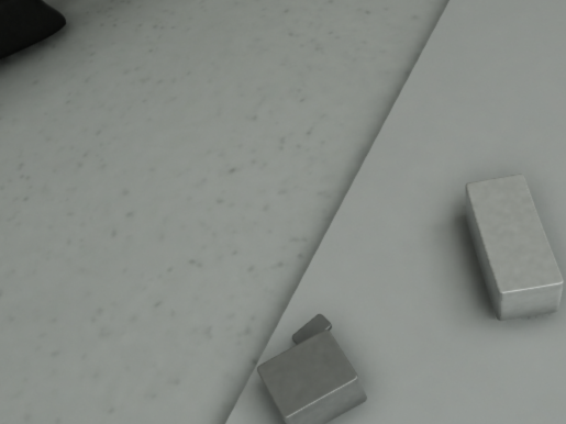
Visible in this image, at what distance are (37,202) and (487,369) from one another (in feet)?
0.675

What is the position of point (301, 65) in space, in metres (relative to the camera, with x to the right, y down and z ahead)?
(0.009, -0.069, 0.342)

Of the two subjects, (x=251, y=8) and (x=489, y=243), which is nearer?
(x=489, y=243)

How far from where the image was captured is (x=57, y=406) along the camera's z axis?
0.873 ft

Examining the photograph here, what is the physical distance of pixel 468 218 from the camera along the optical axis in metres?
0.256

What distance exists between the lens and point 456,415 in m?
0.224

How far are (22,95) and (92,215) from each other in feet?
0.318

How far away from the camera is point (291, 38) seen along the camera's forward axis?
0.354m

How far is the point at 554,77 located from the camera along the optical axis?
0.963 ft

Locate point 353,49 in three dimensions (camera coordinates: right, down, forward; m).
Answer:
(0.033, -0.076, 0.340)

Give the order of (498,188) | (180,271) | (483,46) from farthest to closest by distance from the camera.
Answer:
(483,46) → (180,271) → (498,188)

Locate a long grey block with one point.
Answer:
[515, 256]

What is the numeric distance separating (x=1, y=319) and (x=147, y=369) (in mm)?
70

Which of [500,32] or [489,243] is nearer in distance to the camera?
[489,243]

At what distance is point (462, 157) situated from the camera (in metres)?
0.280

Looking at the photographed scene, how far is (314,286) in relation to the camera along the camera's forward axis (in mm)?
262

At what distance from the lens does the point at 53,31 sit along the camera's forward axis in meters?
0.392

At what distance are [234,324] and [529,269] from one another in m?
0.107
